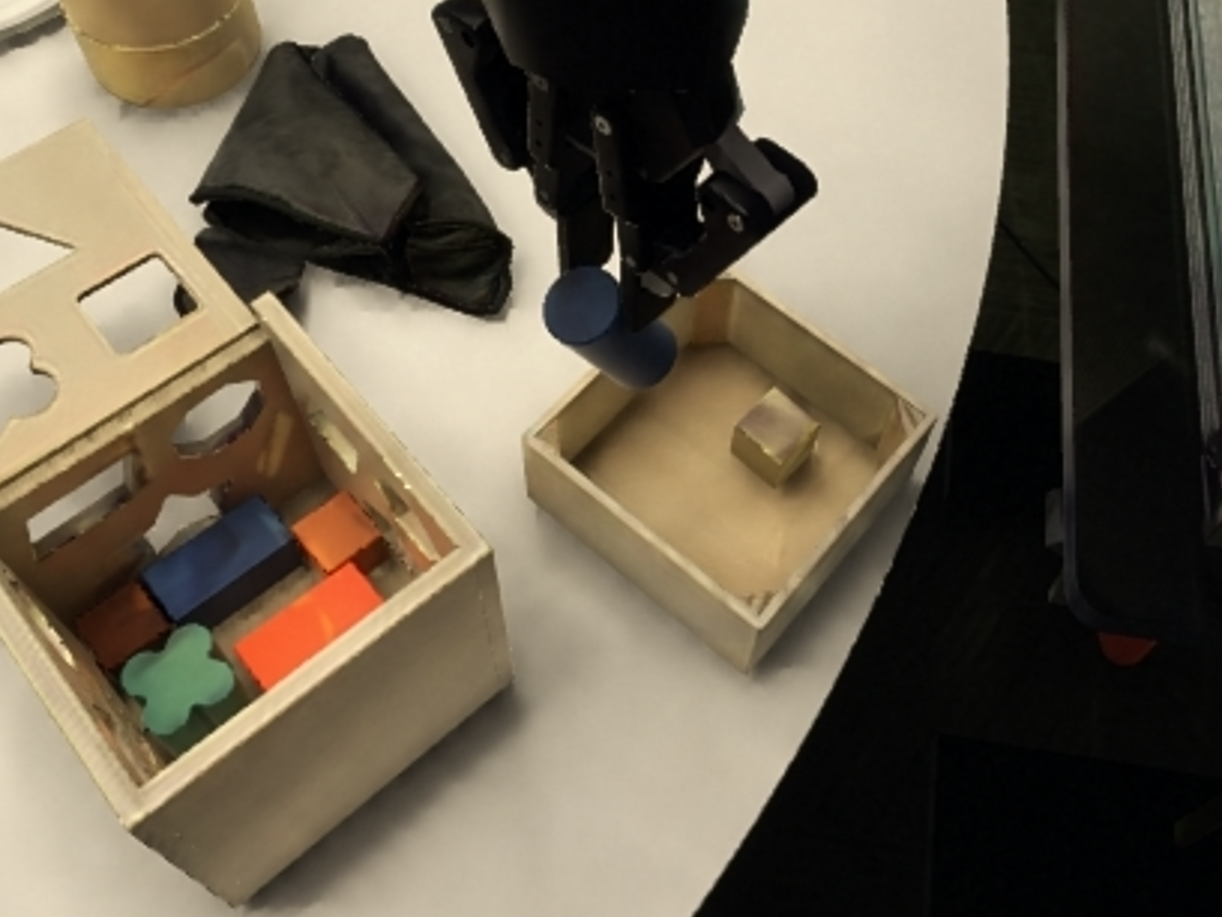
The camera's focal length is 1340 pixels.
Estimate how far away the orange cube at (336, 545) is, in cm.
54.3
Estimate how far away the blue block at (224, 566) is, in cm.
58.3
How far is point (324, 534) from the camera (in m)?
0.576
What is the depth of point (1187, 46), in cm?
66.2
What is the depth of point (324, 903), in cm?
52.8
